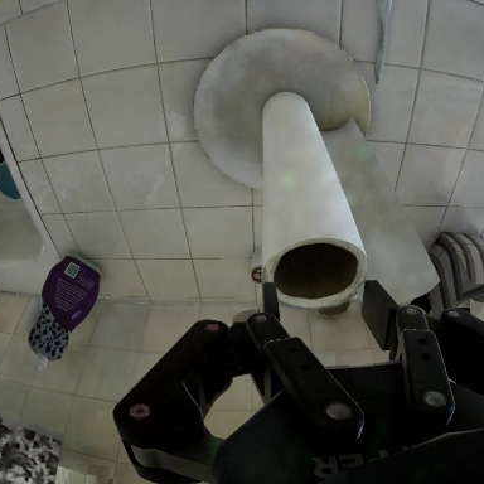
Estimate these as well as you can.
To aim directly at the white paper roll @ [361, 231], the end effector must shift, in its own camera frame, up.
Relative to my fingers, the large plate @ [248, 80] is on my left.
To aim directly at the large plate @ [248, 80], the end effector must shift, in its own camera frame, up.
In this image, the white paper roll @ [361, 231] sits on the gripper's right.
The lateral move that lines the hand up with the surface at [357, 117] is 0.088 metres right.
Horizontally, the surface at [390, 275] is offset from the gripper to the right.
To line the gripper up with the surface at [352, 194], it needs to move 0.054 metres right.
The estimated depth of the large plate @ [248, 80] from the camera is 0.355 metres.
